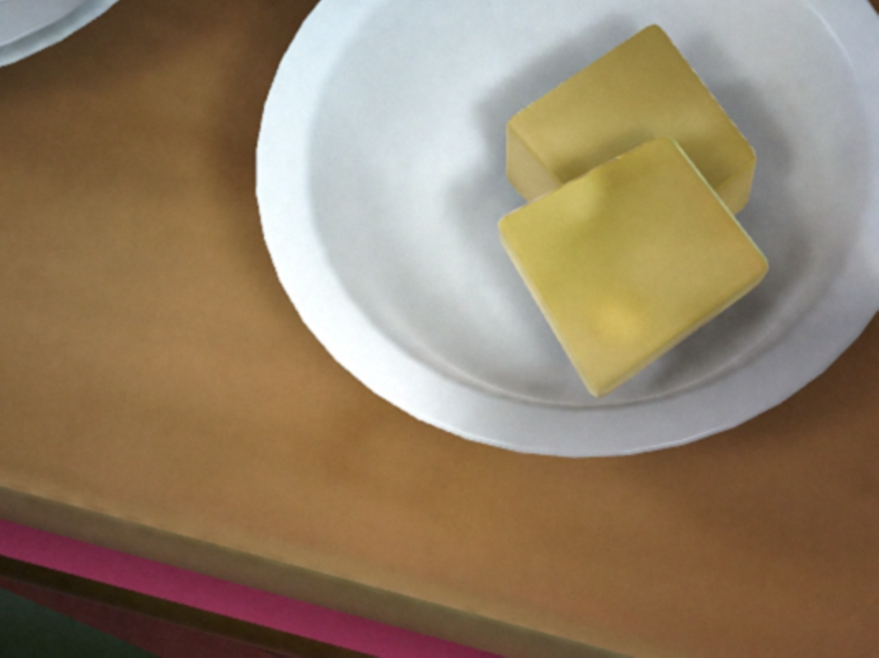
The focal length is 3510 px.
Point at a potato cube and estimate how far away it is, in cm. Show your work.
Location: (612, 226)
Edge pixels: (543, 314), (713, 190)
Apparent size = √((713 - 543)² + (314 - 190)²) = 210 px
Actual size ≈ 3.0 cm
Distance = focal length · actual size / apparent size = 3510 · 3.0 / 210 = 50.1 cm
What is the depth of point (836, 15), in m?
0.51
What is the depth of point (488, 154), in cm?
53.9
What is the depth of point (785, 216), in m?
0.52
